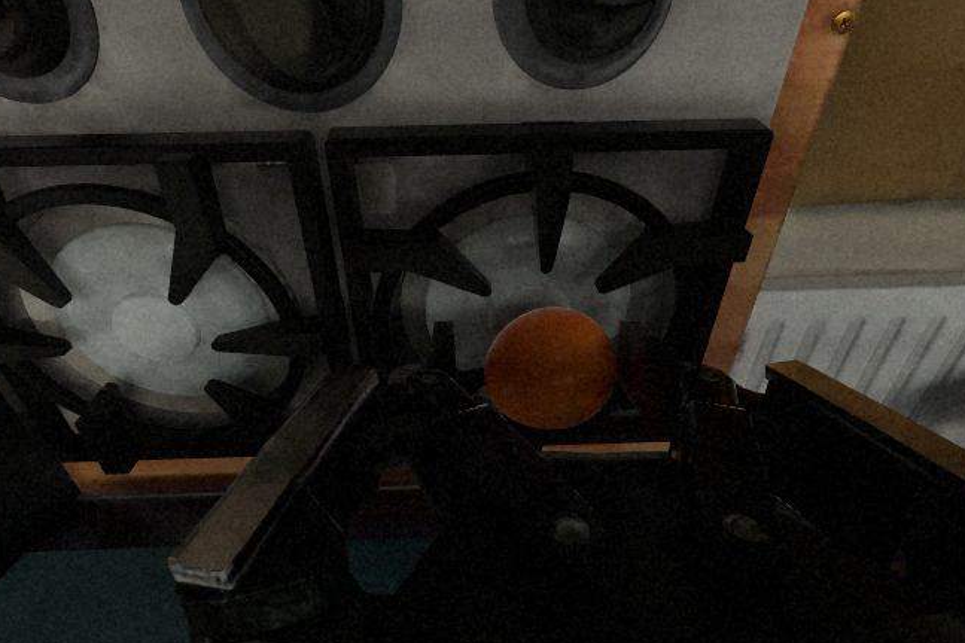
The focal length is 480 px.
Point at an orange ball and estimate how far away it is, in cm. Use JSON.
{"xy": [569, 360], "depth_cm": 14.5}
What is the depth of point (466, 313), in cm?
18.0
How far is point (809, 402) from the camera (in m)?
0.110
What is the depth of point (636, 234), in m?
0.171
